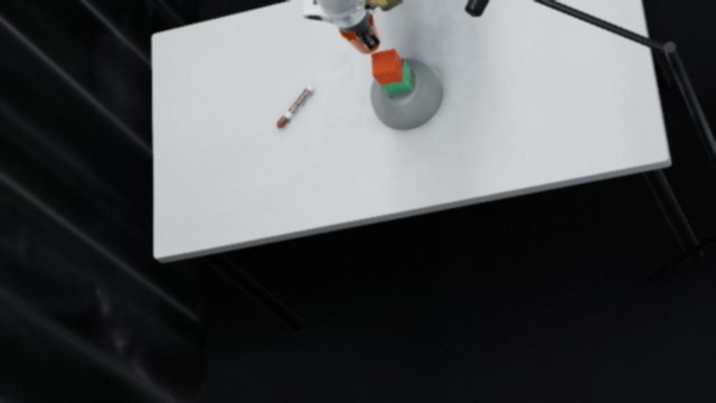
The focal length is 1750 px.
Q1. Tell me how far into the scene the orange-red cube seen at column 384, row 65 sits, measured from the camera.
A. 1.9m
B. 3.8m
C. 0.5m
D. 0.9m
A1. B

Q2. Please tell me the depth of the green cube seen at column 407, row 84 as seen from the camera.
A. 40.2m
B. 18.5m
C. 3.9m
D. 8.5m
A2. C

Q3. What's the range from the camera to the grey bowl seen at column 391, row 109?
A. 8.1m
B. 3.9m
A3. B

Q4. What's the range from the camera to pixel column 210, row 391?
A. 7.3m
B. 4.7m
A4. B

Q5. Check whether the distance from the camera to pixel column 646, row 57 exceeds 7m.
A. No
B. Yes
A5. A

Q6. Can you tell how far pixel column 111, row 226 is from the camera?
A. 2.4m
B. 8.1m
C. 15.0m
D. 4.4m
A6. D

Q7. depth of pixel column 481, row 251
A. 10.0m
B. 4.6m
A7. B

